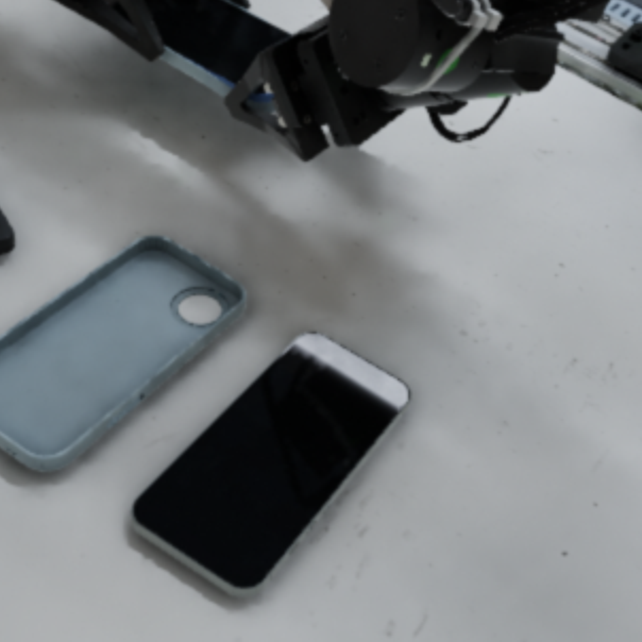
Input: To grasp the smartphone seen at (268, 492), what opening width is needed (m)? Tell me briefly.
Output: About 0.073m across.
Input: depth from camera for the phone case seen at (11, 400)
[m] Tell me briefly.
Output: Its depth is about 0.479m.
